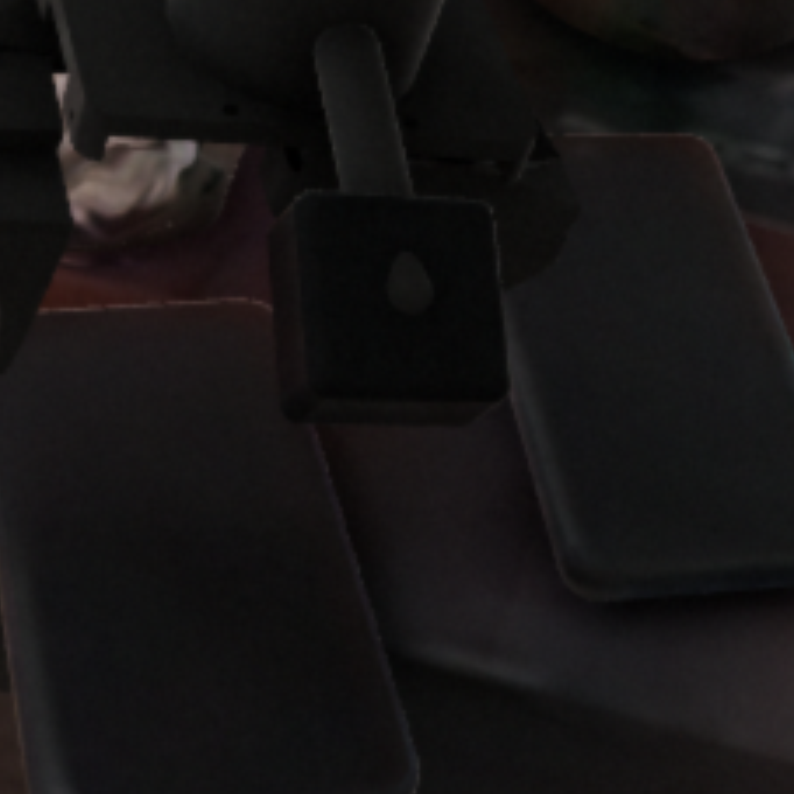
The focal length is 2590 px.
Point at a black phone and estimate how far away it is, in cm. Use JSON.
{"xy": [166, 722], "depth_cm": 57.0}
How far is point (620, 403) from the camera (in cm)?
67.1
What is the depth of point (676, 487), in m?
0.651
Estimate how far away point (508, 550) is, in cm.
64.1
